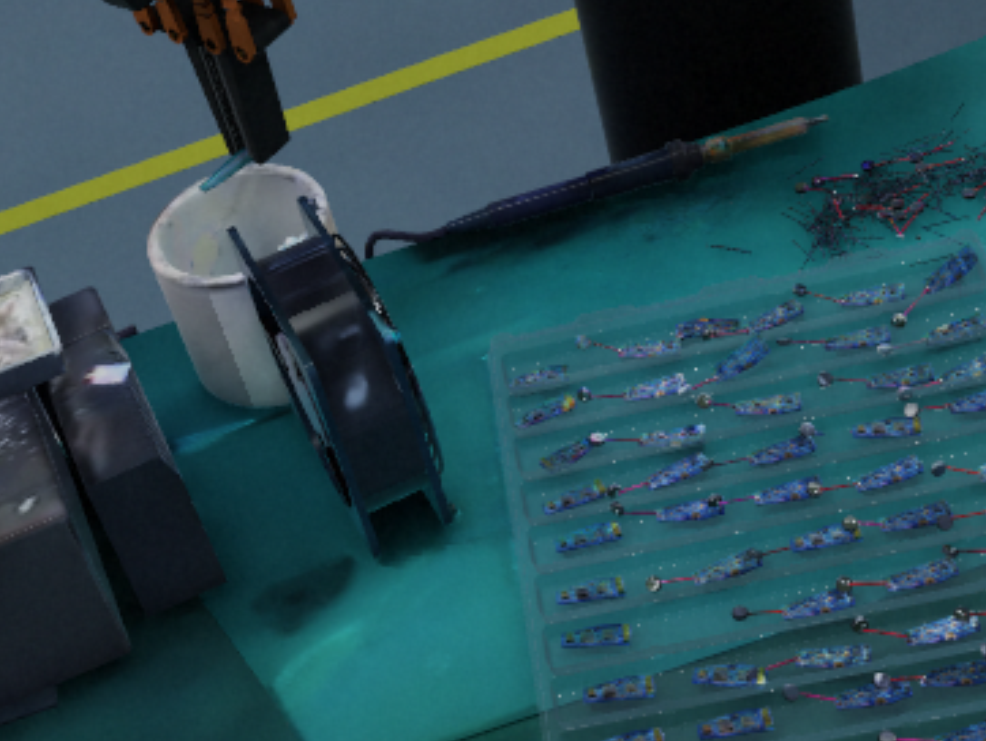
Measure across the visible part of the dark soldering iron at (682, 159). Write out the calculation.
Real size ≈ 17.6 cm
Edge pixels: (468, 231), (811, 117)
Size in the image = √((811 − 468)² + (231 − 117)²) = 361 px
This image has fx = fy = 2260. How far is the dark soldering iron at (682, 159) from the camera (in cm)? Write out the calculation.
Distance from the camera = focal length × real size ÷ size in the image = 2260 × 17.6 ÷ 361 = 110.2 cm
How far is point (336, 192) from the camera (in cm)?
247.8
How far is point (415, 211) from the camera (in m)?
2.413
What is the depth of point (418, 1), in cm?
271.7
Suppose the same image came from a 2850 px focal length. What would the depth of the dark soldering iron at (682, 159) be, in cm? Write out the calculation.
Distance from the camera = focal length × real size ÷ size in the image = 2850 × 17.6 ÷ 361 = 138.9 cm
